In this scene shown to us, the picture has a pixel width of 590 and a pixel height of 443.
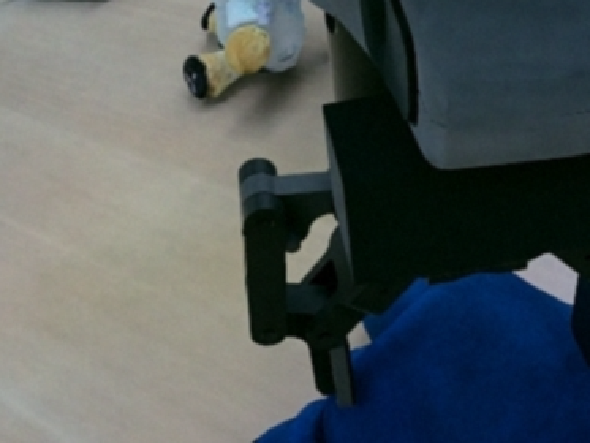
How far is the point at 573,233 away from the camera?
5.91 inches

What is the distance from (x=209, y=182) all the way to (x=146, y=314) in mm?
112

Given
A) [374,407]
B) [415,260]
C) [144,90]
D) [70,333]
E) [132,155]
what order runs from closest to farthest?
[415,260] < [374,407] < [70,333] < [132,155] < [144,90]

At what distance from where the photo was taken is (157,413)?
390 mm

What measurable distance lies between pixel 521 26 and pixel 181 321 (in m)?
0.337

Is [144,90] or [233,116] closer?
[233,116]

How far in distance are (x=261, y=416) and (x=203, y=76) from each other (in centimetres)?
27.4

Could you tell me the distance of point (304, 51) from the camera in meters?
0.615

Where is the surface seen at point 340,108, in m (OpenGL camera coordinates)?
(0.009, 0.021, -0.153)

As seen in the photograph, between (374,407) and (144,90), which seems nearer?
(374,407)

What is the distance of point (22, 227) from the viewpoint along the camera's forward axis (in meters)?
0.509

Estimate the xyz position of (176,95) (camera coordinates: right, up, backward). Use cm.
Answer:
(-9.0, 9.5, -59.6)

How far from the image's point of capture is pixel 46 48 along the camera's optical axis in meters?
0.680

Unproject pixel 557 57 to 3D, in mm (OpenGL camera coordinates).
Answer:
(37, 23, -117)

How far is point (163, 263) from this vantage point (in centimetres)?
46.7

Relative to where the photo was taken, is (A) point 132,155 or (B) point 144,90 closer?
(A) point 132,155

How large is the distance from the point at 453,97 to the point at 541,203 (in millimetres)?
36

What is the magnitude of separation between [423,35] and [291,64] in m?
0.482

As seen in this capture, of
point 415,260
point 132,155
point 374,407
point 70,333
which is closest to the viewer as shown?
point 415,260

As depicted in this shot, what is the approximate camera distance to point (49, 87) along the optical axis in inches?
24.86

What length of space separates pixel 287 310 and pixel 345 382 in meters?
0.040

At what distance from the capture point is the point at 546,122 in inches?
4.74

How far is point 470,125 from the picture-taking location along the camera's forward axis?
12.1 cm
